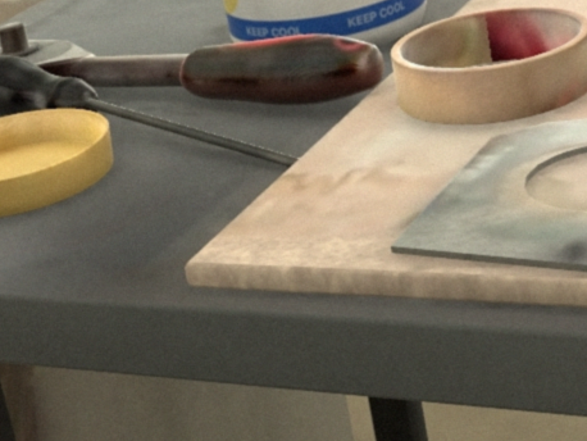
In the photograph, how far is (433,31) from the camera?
685 mm

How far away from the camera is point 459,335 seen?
0.497 m

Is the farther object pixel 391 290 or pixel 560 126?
pixel 560 126

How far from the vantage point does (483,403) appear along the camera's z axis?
504 millimetres

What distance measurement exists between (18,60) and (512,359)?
0.373m

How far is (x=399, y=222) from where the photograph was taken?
55.3cm

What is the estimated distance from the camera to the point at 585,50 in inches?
24.92

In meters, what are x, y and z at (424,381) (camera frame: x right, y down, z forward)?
(0.043, 0.052, 0.510)

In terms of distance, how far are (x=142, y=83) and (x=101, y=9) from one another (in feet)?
0.693

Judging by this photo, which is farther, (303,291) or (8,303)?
(8,303)

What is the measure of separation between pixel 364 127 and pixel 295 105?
3.19 inches

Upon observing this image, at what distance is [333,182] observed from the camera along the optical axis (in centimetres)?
59.9

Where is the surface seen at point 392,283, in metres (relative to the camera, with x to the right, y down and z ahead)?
(0.033, 0.021, 0.518)

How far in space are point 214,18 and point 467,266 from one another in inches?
16.63

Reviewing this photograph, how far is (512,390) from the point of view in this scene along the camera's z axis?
0.497m

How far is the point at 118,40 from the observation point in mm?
892
